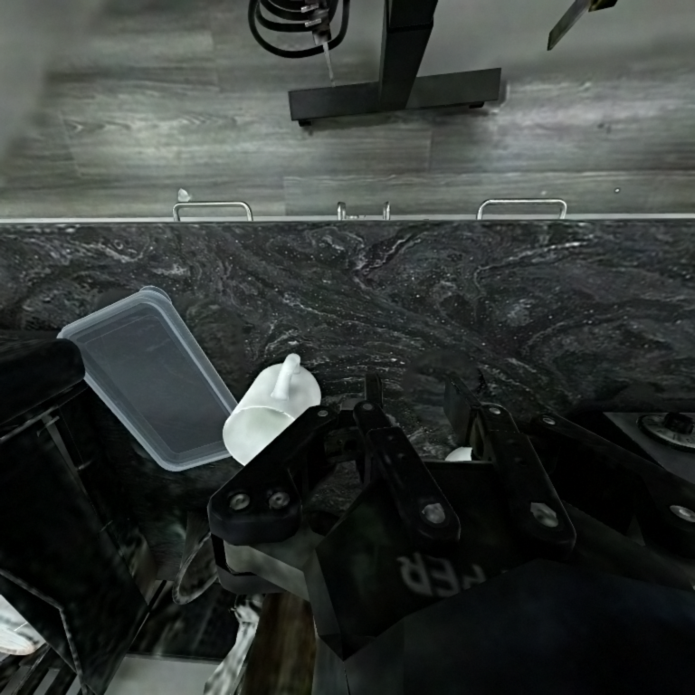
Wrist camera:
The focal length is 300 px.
How far off is the plastic food tub lid at pixel column 131, row 343 from whoever took this picture? around 33.1 centimetres
Compute the depth of the spot at column 380, row 270 in camera coordinates. around 28.3 centimetres
Camera-to-spot at column 42, row 395 range? around 29.6 centimetres
